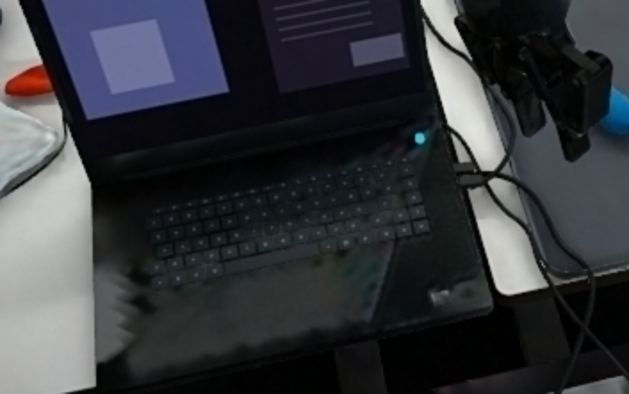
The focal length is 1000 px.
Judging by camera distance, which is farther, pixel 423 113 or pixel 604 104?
pixel 423 113

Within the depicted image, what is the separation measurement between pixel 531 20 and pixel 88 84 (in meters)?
0.602

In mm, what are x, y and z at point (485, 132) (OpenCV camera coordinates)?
(203, -76, 1176)

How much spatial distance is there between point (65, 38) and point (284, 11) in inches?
8.74

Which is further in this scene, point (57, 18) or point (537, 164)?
point (537, 164)

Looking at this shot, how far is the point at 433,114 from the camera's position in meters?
1.158

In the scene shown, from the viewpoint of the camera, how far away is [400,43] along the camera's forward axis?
1.094 m

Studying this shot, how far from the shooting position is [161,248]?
1.110m

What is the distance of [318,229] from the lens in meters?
1.095

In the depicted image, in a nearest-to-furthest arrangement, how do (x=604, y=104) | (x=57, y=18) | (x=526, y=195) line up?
(x=604, y=104)
(x=57, y=18)
(x=526, y=195)

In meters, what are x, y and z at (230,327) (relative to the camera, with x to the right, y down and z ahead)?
(-0.083, 0.131, 1.047)

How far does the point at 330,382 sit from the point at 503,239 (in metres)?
0.810

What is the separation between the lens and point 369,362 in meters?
1.808

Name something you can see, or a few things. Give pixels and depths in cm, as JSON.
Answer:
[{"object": "black laptop", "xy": [228, 136], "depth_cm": 114.5}]

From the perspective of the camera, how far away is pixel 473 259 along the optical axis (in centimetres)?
104.7

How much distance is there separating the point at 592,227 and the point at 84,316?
1.813ft

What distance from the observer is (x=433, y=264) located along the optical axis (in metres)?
1.051

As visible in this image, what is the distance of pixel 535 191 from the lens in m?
1.118
